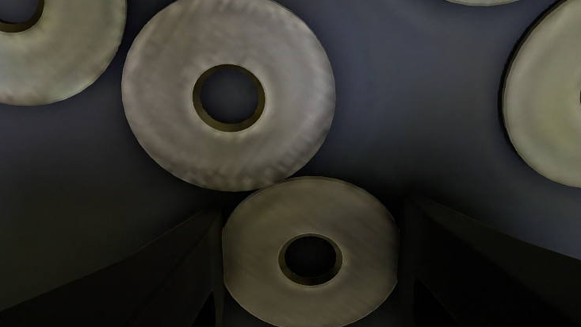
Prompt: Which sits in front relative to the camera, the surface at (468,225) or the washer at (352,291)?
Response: the surface at (468,225)

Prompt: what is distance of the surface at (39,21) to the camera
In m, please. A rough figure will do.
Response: ~0.09 meters

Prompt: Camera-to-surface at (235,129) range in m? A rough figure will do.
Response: ~0.10 meters

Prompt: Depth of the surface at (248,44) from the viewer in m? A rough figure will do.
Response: ~0.09 meters

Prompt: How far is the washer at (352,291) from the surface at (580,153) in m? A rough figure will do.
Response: ~0.04 meters

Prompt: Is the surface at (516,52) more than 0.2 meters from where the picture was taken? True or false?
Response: false

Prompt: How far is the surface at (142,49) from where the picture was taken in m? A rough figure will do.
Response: ~0.09 meters

